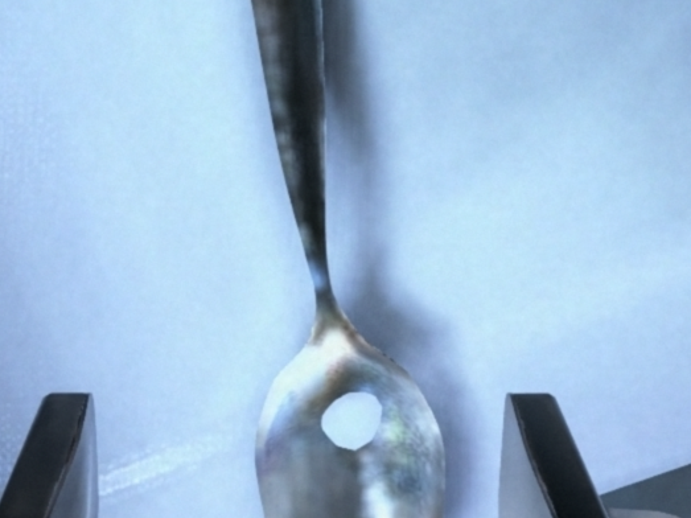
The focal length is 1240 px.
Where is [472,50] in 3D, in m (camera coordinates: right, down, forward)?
(0.022, -0.036, 0.213)

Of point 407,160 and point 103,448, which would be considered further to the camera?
point 103,448

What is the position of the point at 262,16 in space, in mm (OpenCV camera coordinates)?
(-14, -41, 205)

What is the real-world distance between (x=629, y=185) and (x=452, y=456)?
6.1cm

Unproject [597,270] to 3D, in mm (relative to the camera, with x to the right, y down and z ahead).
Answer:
(45, 2, 226)

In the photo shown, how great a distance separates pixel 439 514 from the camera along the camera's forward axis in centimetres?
22.9

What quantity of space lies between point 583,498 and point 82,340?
0.120 metres

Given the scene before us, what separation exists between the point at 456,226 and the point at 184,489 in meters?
0.075

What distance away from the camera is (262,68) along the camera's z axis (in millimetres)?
217

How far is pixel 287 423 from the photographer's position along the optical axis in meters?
0.234

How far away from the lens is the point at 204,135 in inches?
8.73

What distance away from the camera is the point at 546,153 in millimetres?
219

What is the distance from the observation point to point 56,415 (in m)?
0.163

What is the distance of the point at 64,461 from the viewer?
15.3 cm

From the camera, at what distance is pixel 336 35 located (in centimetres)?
21.4

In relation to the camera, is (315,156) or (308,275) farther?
(308,275)

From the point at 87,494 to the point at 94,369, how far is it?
8.1cm

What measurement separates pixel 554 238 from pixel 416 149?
1.17 inches

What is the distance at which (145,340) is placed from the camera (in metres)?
0.237
